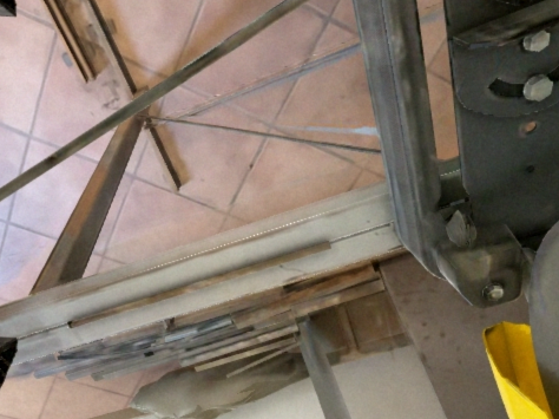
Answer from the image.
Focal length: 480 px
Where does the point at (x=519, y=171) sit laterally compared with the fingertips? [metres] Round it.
Right: 0.29 m

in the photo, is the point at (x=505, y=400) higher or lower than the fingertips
Lower

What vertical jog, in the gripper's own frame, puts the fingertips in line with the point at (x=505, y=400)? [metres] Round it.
Down: 0.15 m

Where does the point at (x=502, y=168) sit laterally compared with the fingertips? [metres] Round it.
Right: 0.28 m

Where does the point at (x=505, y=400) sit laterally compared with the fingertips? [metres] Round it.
Right: 0.26 m

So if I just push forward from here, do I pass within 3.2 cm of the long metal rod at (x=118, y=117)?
No

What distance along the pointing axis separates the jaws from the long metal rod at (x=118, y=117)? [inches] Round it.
6 in

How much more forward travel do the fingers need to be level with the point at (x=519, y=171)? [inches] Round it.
8 in

